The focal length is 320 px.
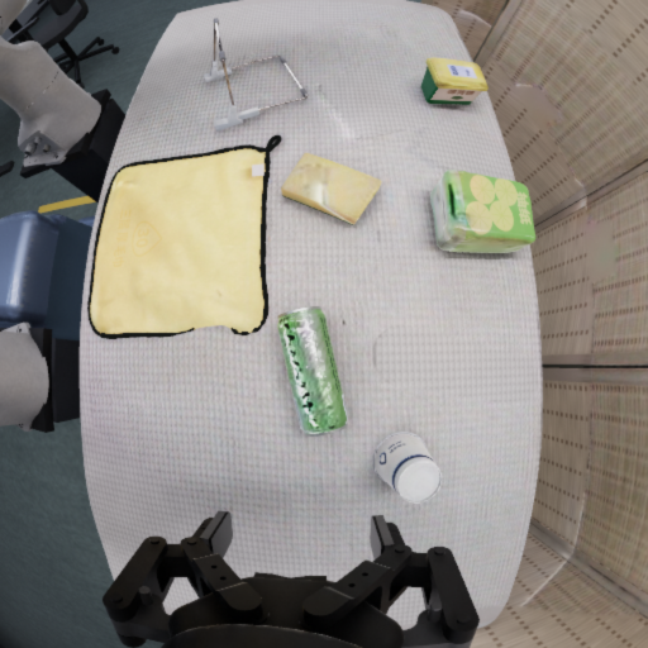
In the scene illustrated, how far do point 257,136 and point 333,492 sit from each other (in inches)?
20.65

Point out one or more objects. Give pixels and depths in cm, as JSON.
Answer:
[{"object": "green tissue pack", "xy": [487, 206], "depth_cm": 34.9}, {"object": "wire rack", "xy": [238, 119], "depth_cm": 41.8}, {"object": "box", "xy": [430, 89], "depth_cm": 40.8}, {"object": "yellow towel", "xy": [167, 213], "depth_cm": 40.8}, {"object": "yellow sponge", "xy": [332, 198], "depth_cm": 38.6}, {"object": "white cup", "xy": [408, 452], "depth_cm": 32.8}]

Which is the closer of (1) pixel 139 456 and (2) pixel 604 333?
(1) pixel 139 456

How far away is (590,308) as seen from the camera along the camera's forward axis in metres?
0.541

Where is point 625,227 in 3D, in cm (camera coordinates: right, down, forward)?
(66.6, -21.4, 45.5)

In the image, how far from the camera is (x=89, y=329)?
0.393m

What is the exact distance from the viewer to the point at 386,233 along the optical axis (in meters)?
0.410

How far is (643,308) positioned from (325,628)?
68.9 centimetres

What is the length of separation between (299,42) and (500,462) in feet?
2.670

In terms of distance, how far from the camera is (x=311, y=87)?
1.438 feet

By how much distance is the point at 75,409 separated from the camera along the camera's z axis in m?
0.431

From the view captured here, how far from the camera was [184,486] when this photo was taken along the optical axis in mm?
372

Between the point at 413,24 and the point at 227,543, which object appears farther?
the point at 413,24

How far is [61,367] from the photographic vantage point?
1.327ft

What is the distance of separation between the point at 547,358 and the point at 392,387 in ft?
1.731

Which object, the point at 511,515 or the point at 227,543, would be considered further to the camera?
the point at 511,515

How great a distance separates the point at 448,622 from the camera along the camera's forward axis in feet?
0.226

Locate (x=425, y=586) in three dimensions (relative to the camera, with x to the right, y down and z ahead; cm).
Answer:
(4.8, 12.4, 10.9)
